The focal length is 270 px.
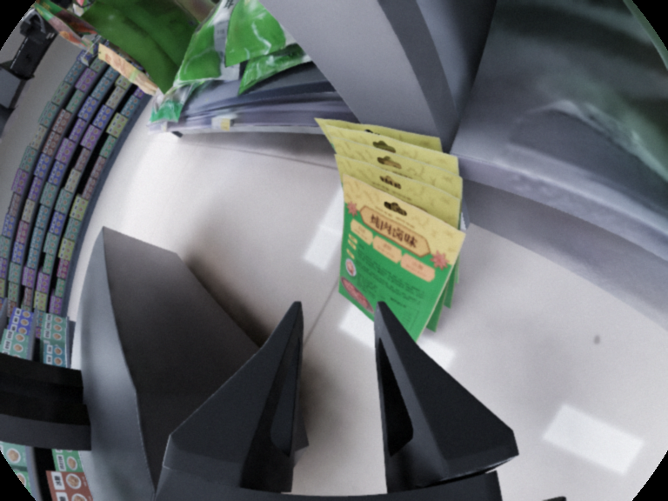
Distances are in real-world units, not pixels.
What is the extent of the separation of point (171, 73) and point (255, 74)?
0.368 metres

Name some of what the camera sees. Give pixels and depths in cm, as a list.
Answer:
- spice packet [422, 155]: 17.0 cm

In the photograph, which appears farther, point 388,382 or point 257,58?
point 257,58

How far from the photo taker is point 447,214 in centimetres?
18.4

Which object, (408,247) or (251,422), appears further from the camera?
(408,247)

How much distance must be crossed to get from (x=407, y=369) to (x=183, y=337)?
0.297 metres

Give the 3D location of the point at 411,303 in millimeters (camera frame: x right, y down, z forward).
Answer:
(75, 50, 247)

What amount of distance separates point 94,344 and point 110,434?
0.150 m

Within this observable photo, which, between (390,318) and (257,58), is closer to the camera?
(390,318)

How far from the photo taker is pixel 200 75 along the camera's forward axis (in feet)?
1.304

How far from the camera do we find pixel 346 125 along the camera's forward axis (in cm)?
21.0

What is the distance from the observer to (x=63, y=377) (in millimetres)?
273

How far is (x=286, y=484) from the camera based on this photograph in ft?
0.225

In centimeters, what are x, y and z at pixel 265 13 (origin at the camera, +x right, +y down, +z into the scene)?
(-7.9, -27.6, 21.9)

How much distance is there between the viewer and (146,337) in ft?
0.745

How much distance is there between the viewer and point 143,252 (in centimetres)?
45.5

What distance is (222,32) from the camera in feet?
1.016

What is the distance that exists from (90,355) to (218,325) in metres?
0.239
